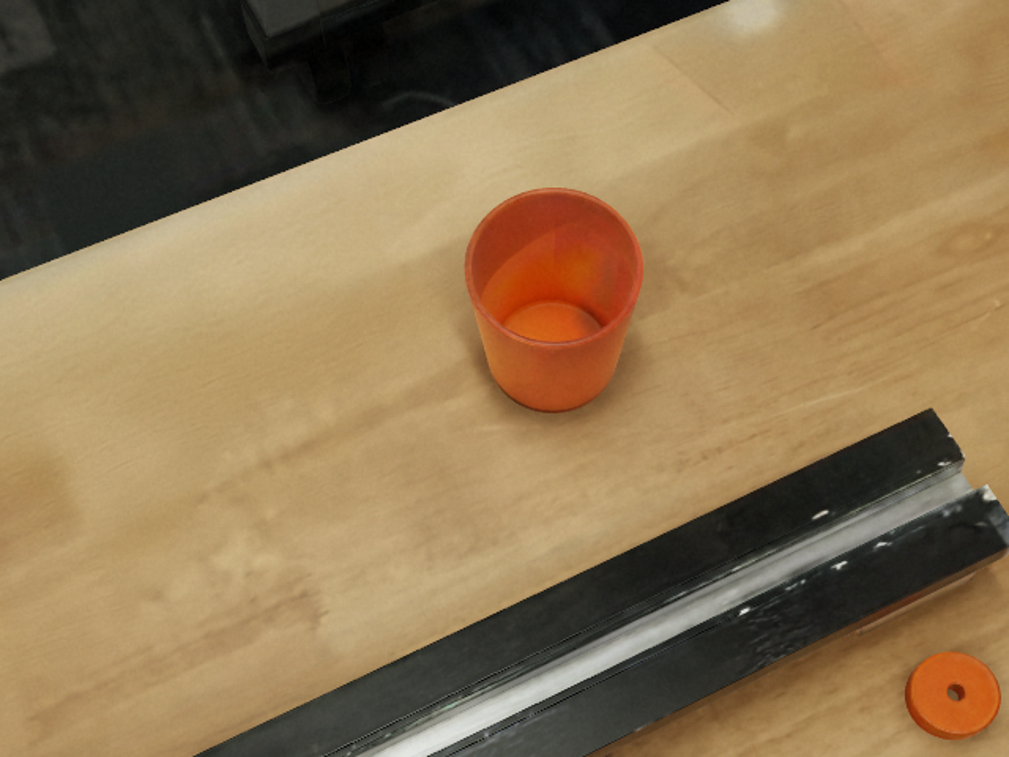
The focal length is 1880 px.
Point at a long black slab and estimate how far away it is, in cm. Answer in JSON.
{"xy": [598, 683], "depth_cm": 73.1}
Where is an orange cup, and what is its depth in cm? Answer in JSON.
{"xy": [562, 330], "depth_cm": 86.9}
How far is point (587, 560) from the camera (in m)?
0.817
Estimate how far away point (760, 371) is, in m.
0.858
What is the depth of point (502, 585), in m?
0.813
